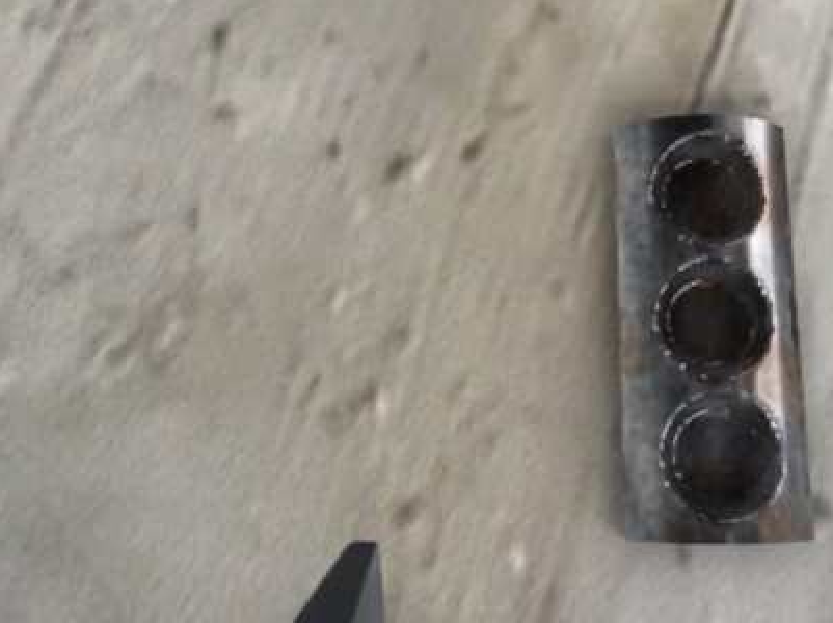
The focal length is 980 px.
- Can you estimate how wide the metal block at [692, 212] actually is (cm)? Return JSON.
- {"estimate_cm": 3.2}
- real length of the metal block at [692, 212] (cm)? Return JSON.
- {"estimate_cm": 7.4}
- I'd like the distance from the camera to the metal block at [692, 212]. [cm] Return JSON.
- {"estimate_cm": 18.3}
